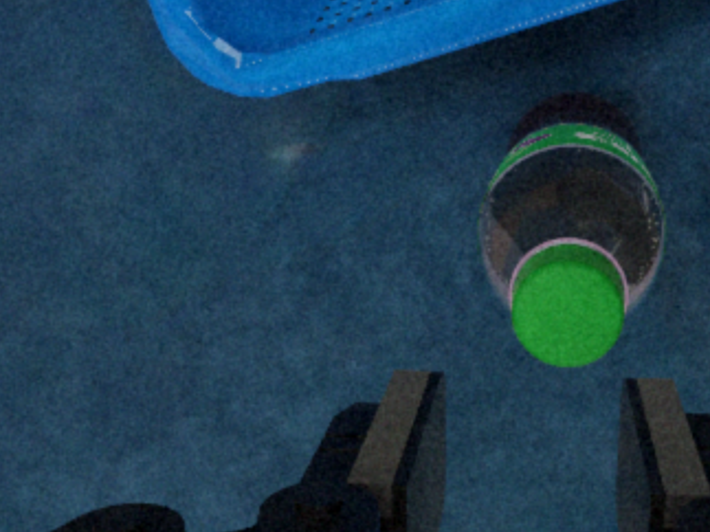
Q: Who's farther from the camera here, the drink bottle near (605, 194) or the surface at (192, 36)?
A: the surface at (192, 36)
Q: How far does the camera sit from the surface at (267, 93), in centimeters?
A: ~42.6 cm
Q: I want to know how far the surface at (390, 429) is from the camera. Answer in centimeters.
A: ~13.5 cm
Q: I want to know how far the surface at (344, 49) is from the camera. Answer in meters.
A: ~0.415 m
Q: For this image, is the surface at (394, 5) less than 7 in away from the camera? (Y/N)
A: N
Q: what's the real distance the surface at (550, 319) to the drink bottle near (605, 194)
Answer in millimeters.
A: ~60 mm
